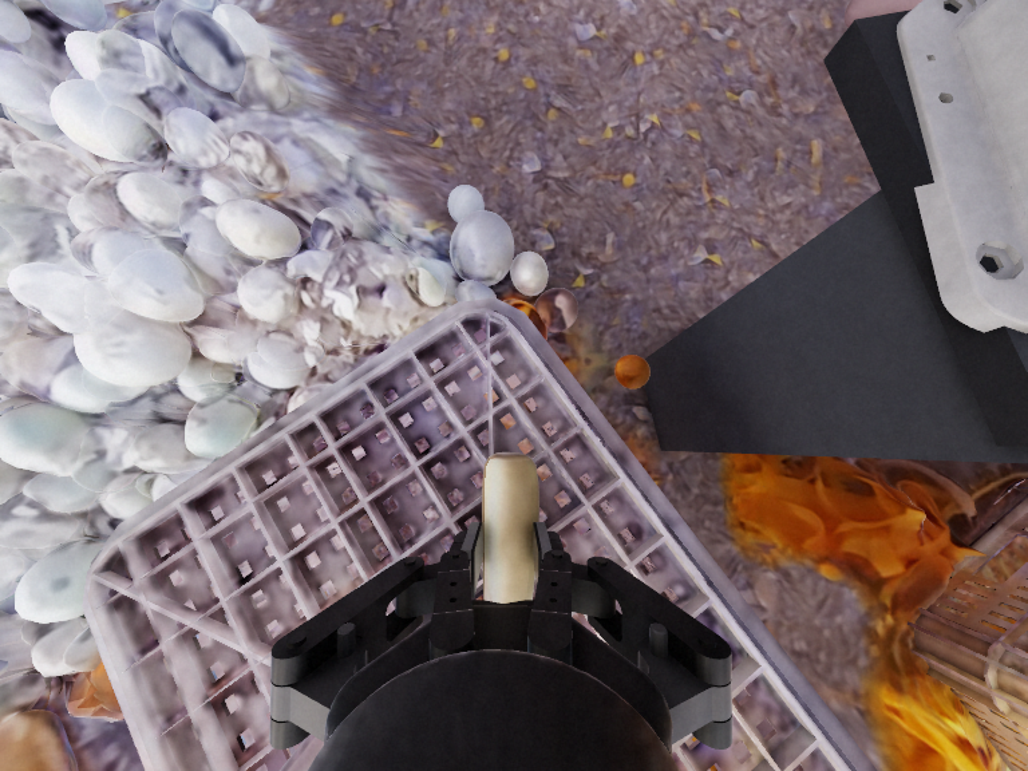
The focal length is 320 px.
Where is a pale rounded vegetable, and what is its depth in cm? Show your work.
Position in the image: (113, 202)
Edge pixels: (123, 228), (144, 172)
Apparent size = √((144 − 123)² + (228 − 172)²) = 60 px
True size ≈ 7.4 cm
Distance = focal length × true size / apparent size = 320 × 7.4 / 60 = 39.5 cm
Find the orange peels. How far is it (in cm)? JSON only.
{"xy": [901, 520], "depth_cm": 41.4}
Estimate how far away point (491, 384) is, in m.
0.231
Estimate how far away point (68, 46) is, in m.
0.408
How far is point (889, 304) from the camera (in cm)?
17.2
